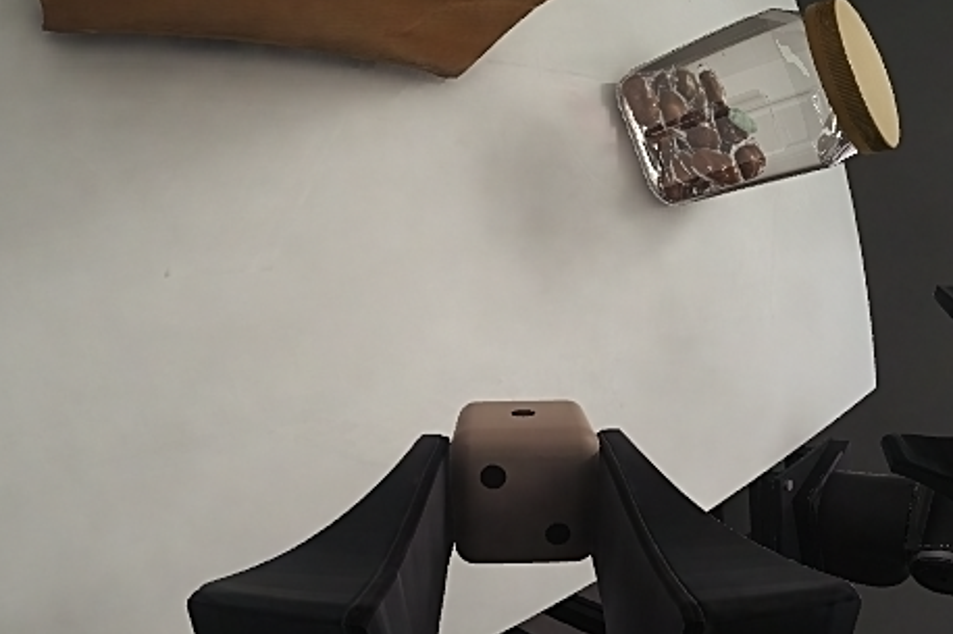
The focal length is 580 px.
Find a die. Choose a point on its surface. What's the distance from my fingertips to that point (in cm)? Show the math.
Where the fingertips would meet: pixel (523, 472), depth ≈ 12.5 cm
Die: pixel (521, 506), depth ≈ 11.2 cm
Forward = object depth - fingertip depth = 11.2 - 12.5 = -1.3 cm
Right of the fingertips ≈ -0.1 cm
Down from the fingertips ≈ 0.5 cm
Total distance = sqrt(forward^2 + right^2 + down^2) = sqrt((-1.3)^2 + (-0.1)^2 + 0.5^2) = 1.4 cm
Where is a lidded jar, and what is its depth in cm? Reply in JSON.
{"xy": [704, 107], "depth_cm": 28.8}
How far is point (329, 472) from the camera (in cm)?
23.5
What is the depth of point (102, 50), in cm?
17.3
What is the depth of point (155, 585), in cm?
19.1
